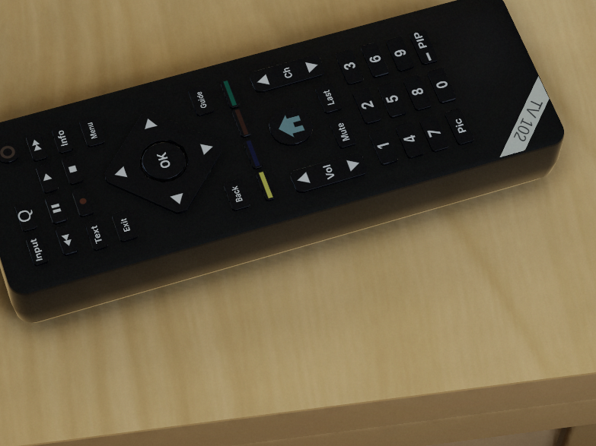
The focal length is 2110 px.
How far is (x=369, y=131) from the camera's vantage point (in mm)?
584

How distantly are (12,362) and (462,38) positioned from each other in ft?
0.513

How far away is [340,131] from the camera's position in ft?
1.910

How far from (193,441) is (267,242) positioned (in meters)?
0.058

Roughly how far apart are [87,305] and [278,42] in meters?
0.108

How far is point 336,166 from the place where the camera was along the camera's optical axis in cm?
57.7

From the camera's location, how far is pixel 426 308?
0.587 metres

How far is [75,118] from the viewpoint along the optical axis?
0.583 m

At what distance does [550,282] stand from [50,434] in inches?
5.73

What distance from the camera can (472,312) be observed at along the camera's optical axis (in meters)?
0.586

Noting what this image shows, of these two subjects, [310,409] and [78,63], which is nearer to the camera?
[310,409]

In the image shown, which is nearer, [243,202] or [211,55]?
[243,202]

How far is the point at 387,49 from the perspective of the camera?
59.7cm

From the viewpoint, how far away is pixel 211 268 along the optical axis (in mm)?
580

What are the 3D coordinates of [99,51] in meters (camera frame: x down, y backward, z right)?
(-0.051, -0.626, -0.059)

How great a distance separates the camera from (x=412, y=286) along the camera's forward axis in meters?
0.590

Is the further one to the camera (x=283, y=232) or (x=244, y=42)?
(x=244, y=42)

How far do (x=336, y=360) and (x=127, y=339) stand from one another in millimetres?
58

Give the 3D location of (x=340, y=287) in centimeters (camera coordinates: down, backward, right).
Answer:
(1.8, -58.9, 1.2)

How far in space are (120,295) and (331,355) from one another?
0.197 ft

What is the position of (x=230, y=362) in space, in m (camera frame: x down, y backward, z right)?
(0.038, -0.577, -0.019)
